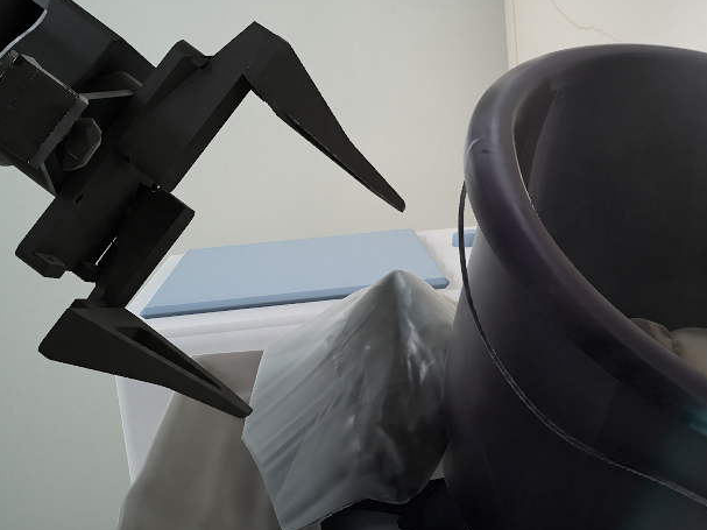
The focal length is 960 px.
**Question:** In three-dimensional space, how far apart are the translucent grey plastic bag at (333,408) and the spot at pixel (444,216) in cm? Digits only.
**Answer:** 129

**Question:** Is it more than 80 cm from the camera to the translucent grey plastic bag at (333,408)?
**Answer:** No.

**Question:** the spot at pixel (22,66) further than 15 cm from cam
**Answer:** Yes.

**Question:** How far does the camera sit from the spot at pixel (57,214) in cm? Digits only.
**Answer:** 36

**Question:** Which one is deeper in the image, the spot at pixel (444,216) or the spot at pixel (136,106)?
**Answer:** spot at pixel (444,216)

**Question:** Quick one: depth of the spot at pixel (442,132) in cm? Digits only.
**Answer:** 181

